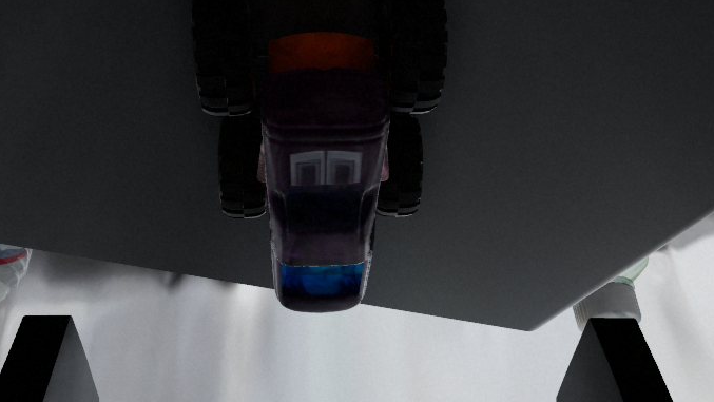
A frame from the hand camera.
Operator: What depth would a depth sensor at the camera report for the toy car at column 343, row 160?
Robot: approximately 140 mm
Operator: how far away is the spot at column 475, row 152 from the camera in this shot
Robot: approximately 206 mm
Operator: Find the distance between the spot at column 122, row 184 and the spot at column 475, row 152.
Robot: approximately 105 mm
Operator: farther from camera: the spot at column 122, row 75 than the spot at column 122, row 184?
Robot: no
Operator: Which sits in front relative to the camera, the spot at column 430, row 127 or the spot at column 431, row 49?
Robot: the spot at column 431, row 49
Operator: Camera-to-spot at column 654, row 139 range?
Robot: approximately 205 mm
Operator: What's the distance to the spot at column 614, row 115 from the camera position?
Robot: approximately 196 mm
